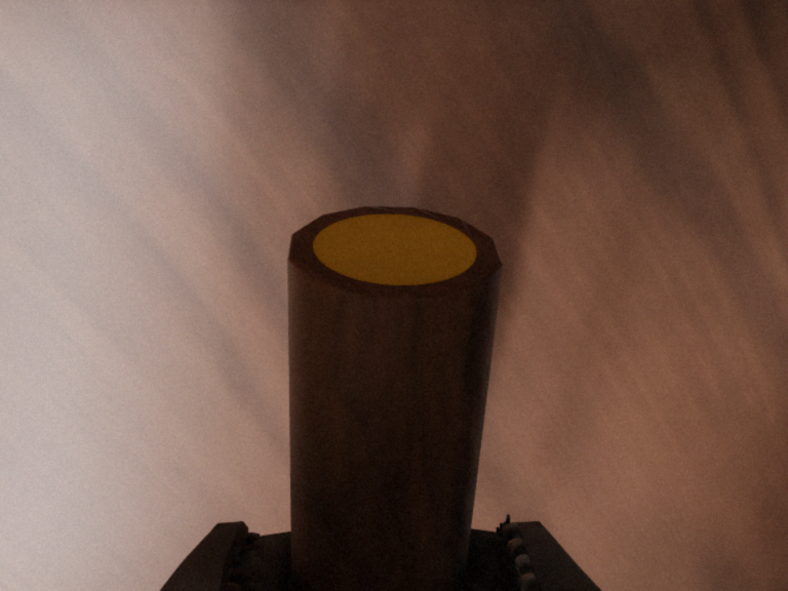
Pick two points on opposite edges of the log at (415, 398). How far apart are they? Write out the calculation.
Physical span: about 1.8 cm
Endpoints: (289, 398), (486, 398)
Apparent span = 486 - 289 = 197 px
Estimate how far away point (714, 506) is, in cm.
18.5
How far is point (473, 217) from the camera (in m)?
0.15
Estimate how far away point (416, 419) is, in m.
0.07
